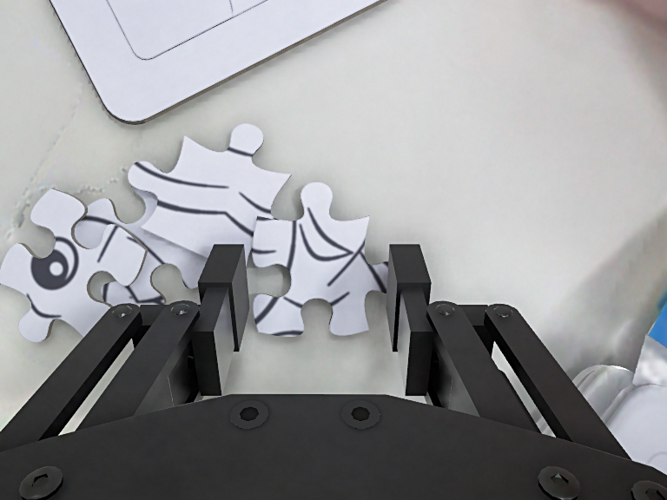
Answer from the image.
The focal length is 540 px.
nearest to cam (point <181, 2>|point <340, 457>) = Point <340, 457>
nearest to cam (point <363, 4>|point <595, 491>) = Point <595, 491>
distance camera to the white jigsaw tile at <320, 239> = 5.2 inches
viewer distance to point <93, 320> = 5.2 inches
